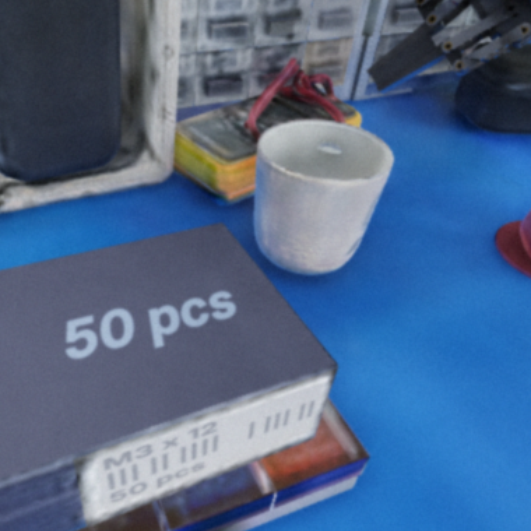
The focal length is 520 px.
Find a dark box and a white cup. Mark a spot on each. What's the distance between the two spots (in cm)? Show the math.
Dark box: pixel (164, 376), depth ≈ 19.9 cm
White cup: pixel (320, 222), depth ≈ 32.7 cm
Offset in the image plane ≈ 11.5 cm
Depth offset = 32.7 − 19.9 = 12.8 cm
Distance = √(offset in the image plane² + depth offset²) = √(11.5² + 12.8²) = 17.2 cm
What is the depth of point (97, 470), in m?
0.181
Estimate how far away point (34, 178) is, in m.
0.408
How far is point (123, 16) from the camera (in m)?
0.429
